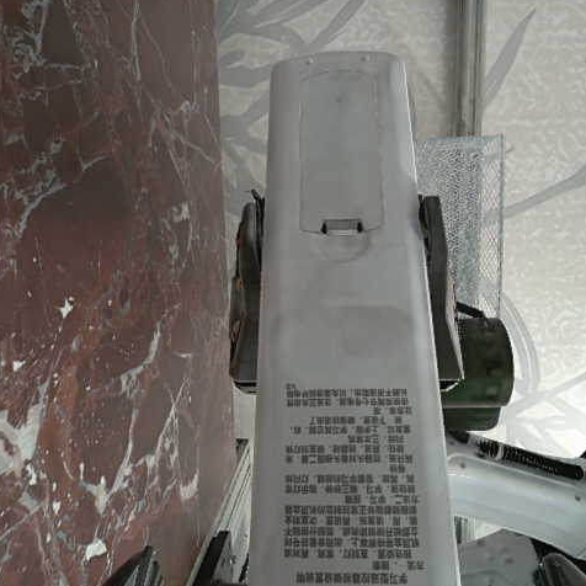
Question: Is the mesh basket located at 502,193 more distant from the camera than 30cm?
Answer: yes

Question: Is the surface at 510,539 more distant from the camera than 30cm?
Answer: yes

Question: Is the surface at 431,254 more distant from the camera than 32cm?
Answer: no

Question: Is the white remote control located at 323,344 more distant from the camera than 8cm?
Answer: yes

